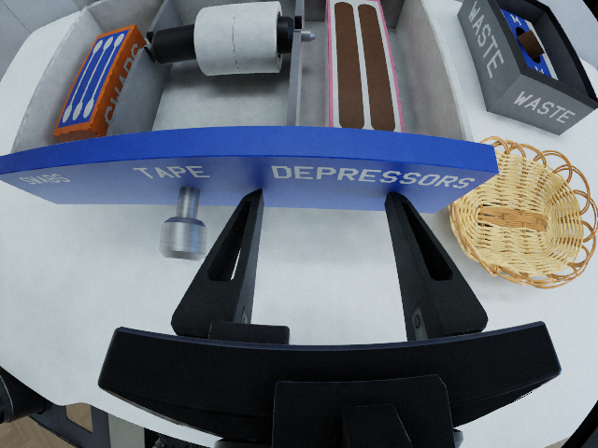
The spot at pixel column 301, row 176 appears at a camera distance of 11.0 cm.
The depth offset of the core near column 532, row 44 relative to the tape roll near column 253, row 49 is 7.6 cm.
Between the yellow wicker basket near column 538, row 264 and the spot at pixel column 461, row 147, the nearer to the camera turns out to be the spot at pixel column 461, row 147.
When the spot at pixel column 572, row 256 and the spot at pixel column 90, row 196 are compared by distance to the camera, the closer is the spot at pixel column 90, row 196.
Along the camera's viewing axis, the spot at pixel column 198, row 132 is 9.5 cm out.
The segment joining the yellow wicker basket near column 538, row 264 and the tape roll near column 253, row 49 has a length of 26.6 cm.
The z-distance from the camera to the spot at pixel column 339, row 144 is 9.3 cm.
The actual distance between the spot at pixel column 339, row 144 and the spot at pixel column 572, row 256 is close to 25.7 cm.
